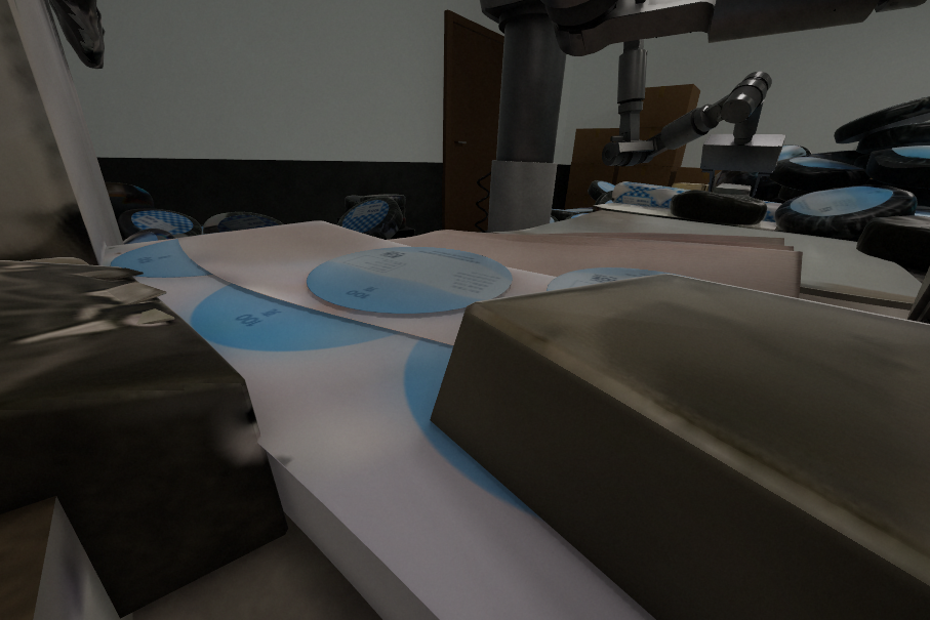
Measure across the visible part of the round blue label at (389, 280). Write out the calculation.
Actual size ~ 14.5 cm
Edge pixels: (306, 280), (512, 280)
Size in pixels = 512 - 306 = 206 px
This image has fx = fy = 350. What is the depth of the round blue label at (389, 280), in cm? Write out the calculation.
Depth = focal length * actual size / size in pixels = 350 * 14.5 / 206 = 24.6 cm
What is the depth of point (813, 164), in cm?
92.1
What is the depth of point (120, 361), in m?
0.10
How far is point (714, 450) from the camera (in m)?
0.06
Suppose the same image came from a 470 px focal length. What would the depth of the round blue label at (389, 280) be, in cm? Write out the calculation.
Depth = focal length * actual size / size in pixels = 470 * 14.5 / 206 = 33.1 cm
